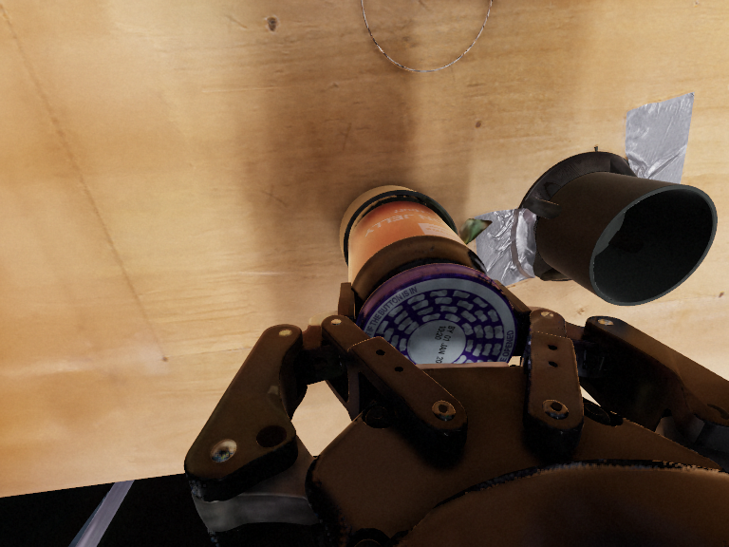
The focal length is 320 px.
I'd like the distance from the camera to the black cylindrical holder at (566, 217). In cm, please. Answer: Somewhere near 21.5 centimeters.
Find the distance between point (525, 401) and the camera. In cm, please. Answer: 8.0 centimeters, roughly.
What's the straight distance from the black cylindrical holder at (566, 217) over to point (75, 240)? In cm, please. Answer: I'd say 34.5 centimeters.
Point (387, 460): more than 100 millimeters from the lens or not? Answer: No.
